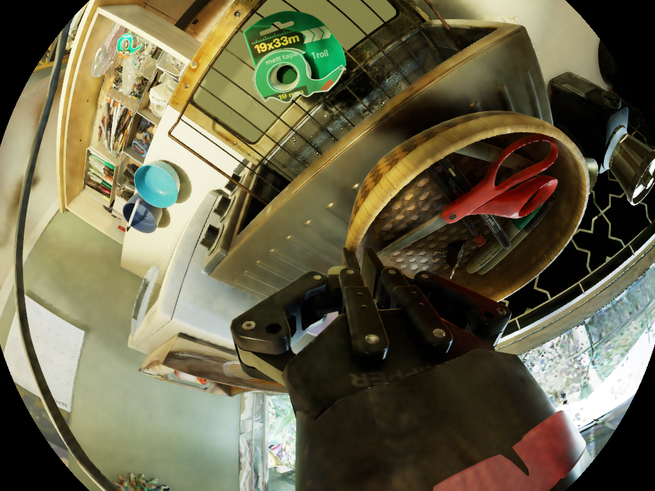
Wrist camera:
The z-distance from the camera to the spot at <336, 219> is 21.1 centimetres.
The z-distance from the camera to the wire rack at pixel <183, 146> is 24.0 centimetres.
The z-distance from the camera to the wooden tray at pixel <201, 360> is 30.5 centimetres.
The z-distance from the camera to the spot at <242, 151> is 33.9 centimetres.
